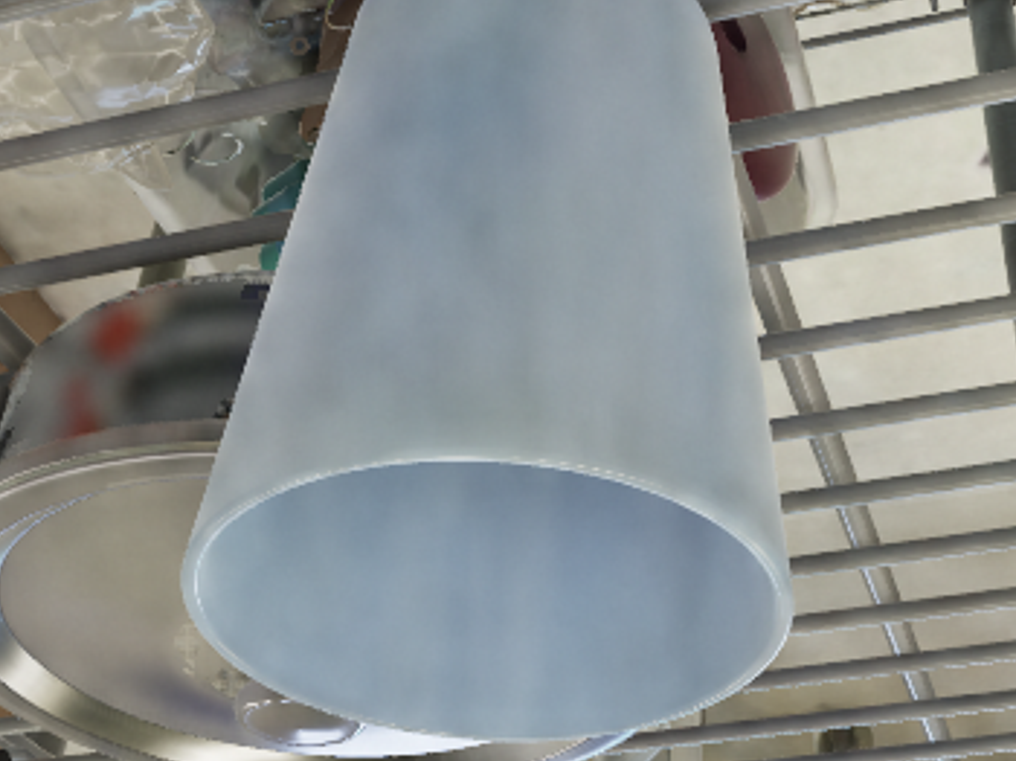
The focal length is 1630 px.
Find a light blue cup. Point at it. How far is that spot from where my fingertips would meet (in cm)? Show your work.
Where the fingertips would meet: at (566, 709), depth ≈ 13.6 cm
Light blue cup: at (541, 326), depth ≈ 12.2 cm
Forward = object depth − fingertip depth = 12.2 − 13.6 = -1.4 cm
Right of the fingertips ≈ -0.1 cm
Down from the fingertips ≈ -3.2 cm
Distance = √(forward² + right² + down²) = √((-1.4)² + (-0.1)² + (-3.2)²) = 3.5 cm
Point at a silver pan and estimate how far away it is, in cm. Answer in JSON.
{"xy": [161, 361], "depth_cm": 19.0}
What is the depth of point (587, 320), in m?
0.124
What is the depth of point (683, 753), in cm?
148.1
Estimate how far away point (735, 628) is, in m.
0.144
